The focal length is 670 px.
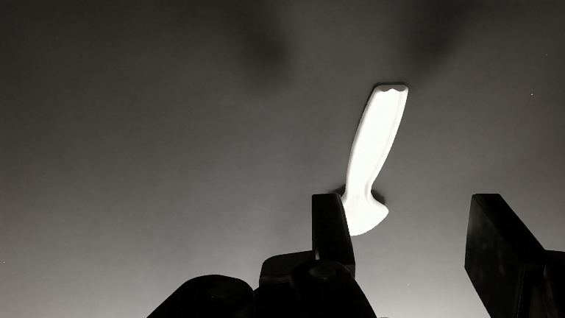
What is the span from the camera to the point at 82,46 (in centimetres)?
16.5

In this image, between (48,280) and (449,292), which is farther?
(449,292)

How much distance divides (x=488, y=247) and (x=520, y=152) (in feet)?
0.31

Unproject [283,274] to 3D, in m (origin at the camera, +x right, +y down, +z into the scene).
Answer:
(0.000, 0.023, 0.132)

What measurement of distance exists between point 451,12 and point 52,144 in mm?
139

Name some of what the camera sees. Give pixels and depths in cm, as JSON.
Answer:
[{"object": "white spoon", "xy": [360, 170], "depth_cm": 25.1}]

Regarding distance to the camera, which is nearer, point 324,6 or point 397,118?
point 324,6

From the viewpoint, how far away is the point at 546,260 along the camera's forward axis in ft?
0.43

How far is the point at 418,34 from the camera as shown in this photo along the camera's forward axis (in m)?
0.16

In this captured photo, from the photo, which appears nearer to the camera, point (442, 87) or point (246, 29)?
point (246, 29)

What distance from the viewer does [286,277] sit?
0.13m

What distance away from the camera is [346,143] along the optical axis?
22.7cm

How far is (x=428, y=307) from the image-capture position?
0.60 meters

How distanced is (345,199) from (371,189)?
0.01 meters

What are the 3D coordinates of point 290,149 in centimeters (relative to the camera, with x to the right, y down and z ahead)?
(0.3, -0.3, 23.2)

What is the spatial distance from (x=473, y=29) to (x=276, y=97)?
59mm

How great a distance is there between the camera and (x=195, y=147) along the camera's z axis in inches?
9.01

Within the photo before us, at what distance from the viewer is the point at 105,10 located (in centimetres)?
15.0
